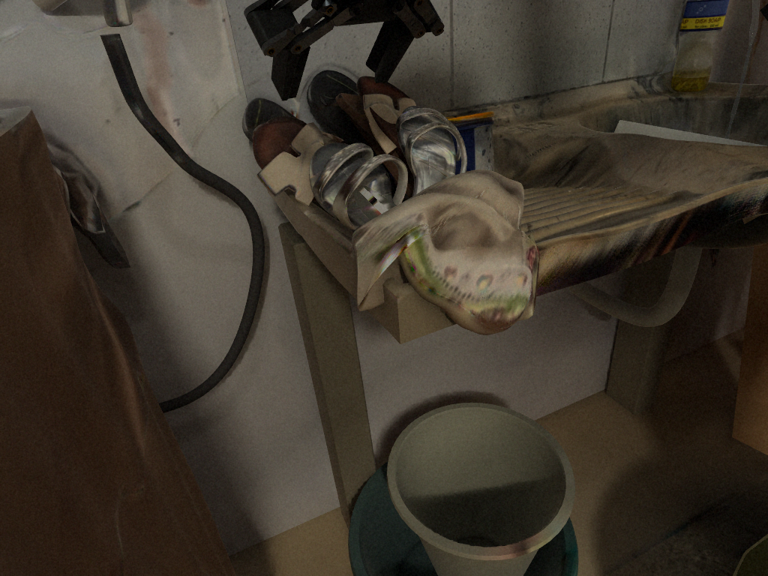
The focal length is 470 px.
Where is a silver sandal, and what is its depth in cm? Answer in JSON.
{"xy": [337, 186], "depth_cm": 56.8}
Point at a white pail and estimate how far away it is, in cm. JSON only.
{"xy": [481, 507], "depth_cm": 107.2}
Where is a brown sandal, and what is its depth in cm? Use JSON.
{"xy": [292, 145], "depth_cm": 59.2}
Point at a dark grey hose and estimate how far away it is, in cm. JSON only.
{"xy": [126, 73], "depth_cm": 51.7}
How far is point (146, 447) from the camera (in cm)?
57.5
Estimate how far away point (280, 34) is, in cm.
30.8
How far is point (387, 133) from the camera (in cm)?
63.9
